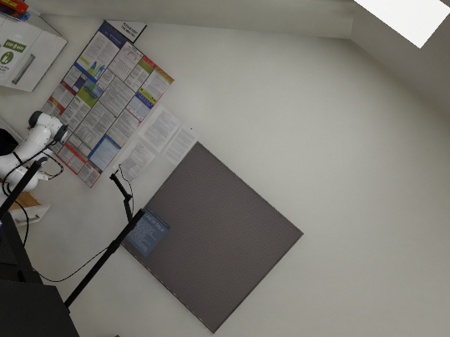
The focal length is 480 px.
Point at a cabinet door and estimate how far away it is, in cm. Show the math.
Location: (30, 78)
Endpoints: (17, 89), (54, 35)
Apparent span = √((54 − 17)² + (89 − 35)²) = 65 px
Actual span ≈ 45.8 cm
Distance from the camera = focal length × actual span ÷ apparent span = 480 × 45.8 ÷ 65 = 338.2 cm
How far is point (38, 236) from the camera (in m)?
3.51
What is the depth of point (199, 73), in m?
3.18
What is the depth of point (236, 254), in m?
3.12
